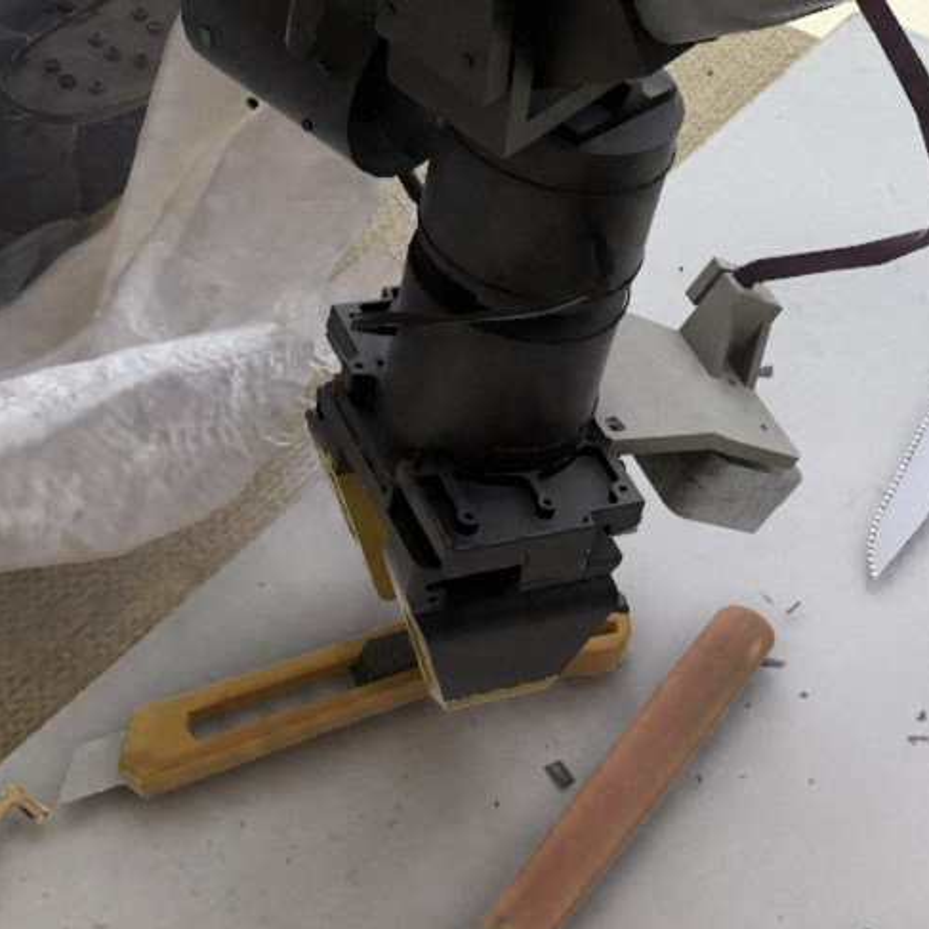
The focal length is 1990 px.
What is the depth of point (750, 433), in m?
0.567
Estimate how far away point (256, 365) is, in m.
0.594
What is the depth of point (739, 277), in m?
0.581
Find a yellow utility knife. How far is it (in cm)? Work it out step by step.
Pixel: (296, 687)
Edges: (219, 681), (248, 761)
Size in pixels = sqrt((248 - 219)**2 + (761 - 681)**2) = 85 px
Actual size ~ 2.6 cm
Distance from the camera = focal length * actual size / size in pixels = 1990 * 2.6 / 85 = 60.9 cm
